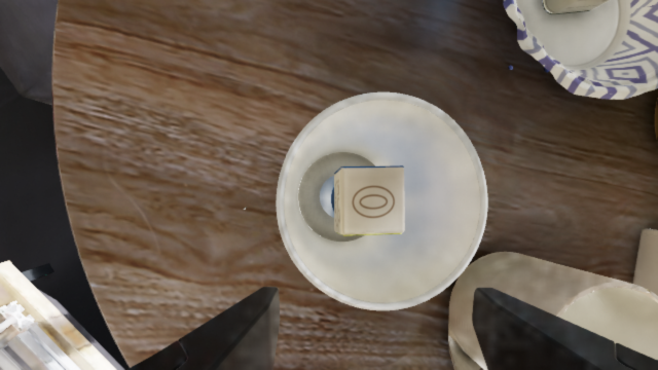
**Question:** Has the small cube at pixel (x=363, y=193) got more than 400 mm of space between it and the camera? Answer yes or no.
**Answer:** No.

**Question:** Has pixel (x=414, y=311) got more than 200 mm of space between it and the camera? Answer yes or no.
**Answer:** Yes.

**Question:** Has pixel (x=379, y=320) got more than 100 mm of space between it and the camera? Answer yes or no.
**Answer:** Yes.

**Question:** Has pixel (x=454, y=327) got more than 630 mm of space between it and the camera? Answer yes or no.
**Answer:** No.

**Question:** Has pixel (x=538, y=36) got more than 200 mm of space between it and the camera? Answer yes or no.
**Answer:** Yes.

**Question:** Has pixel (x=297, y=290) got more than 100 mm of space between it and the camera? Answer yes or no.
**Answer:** Yes.

